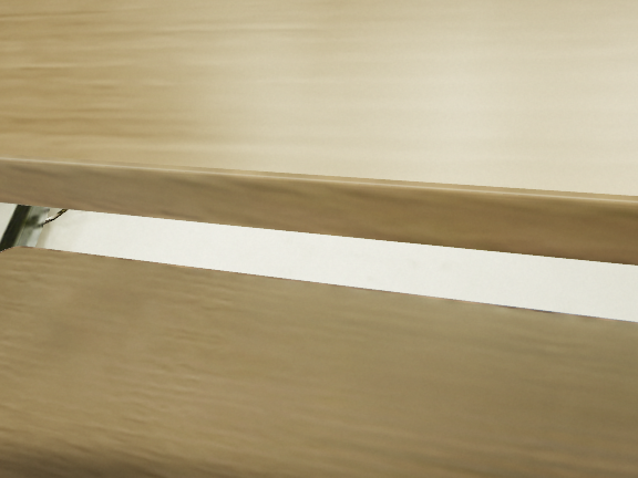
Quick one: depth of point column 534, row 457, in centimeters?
around 23.0 cm

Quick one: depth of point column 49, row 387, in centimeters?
around 29.2 cm

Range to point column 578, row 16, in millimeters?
around 137 mm

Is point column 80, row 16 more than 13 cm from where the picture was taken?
yes

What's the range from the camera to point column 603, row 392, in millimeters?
around 234 mm

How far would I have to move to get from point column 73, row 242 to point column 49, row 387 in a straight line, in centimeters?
around 107.3 cm

